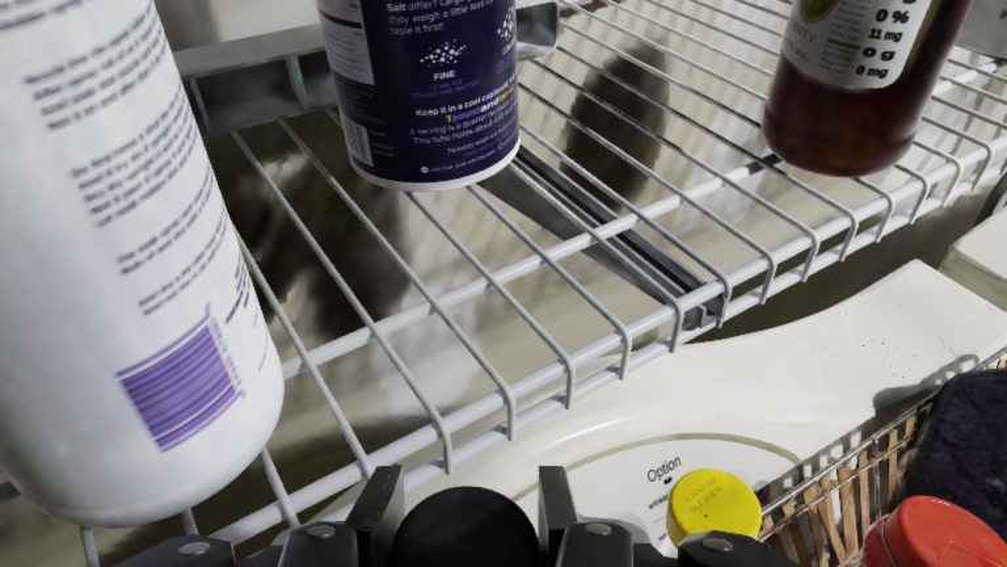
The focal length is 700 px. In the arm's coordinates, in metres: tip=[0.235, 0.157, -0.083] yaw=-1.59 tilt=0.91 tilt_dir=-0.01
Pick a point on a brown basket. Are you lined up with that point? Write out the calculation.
Brown basket: at (817, 496)
Going straight down, the gripper lands at: (473, 543)
Offset right in the image ≈ 0.204 m
Offset up in the image ≈ 0.156 m
Image right, in the arm's axes = (cos(yaw), sin(yaw)) = (cos(-1.59), sin(-1.59)) = (-0.019, -1.000)
Image up, in the arm's axes = (-sin(yaw), cos(yaw)) = (1.000, -0.019)
Move = offset right · image right + offset up · image up = 0.204 · (-0.019, -1.000) + 0.156 · (1.000, -0.019) = (0.152, -0.207) m
New position = tip + move = (0.235, 0.157) + (0.152, -0.207) = (0.387, -0.050) m
Distance to move = √(0.152² + (-0.207)²) = 0.257 m
Lined up (within 0.02 m)? 0.257 ≥ 0.02, so no
